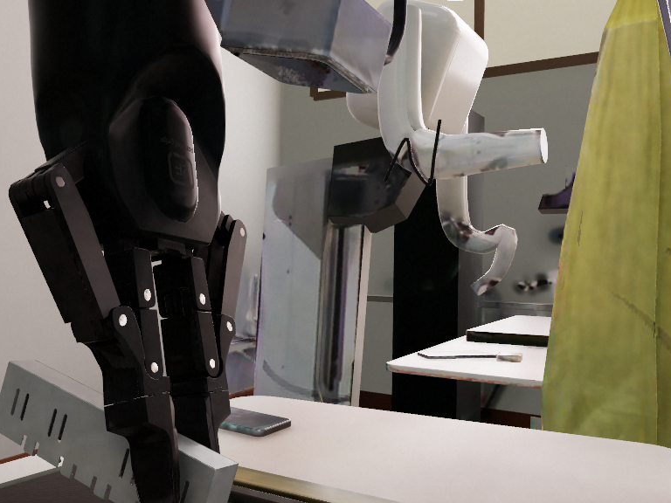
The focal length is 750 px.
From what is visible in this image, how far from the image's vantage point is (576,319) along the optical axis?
3.820ft

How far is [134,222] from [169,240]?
0.02 m

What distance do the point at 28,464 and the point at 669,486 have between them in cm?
61.7

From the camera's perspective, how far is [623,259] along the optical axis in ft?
3.74

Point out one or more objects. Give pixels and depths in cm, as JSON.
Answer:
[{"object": "phone", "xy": [239, 416], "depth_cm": 92.8}]

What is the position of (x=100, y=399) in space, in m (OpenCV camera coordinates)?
(-0.094, 0.060, 0.296)

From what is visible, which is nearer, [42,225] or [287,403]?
[42,225]

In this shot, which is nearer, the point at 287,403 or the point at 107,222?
the point at 107,222

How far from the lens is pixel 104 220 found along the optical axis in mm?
271

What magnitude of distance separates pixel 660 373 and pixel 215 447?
1.01 meters

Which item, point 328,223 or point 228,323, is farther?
point 328,223

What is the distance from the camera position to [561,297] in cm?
119.0

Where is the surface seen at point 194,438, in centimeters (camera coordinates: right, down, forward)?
(-5.4, 7.2, 28.5)

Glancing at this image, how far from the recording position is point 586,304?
1.16 metres

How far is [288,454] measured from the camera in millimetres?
792

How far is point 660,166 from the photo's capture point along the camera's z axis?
1138mm

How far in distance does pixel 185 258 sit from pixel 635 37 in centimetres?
103.6

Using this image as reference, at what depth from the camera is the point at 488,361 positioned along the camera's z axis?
1912 mm
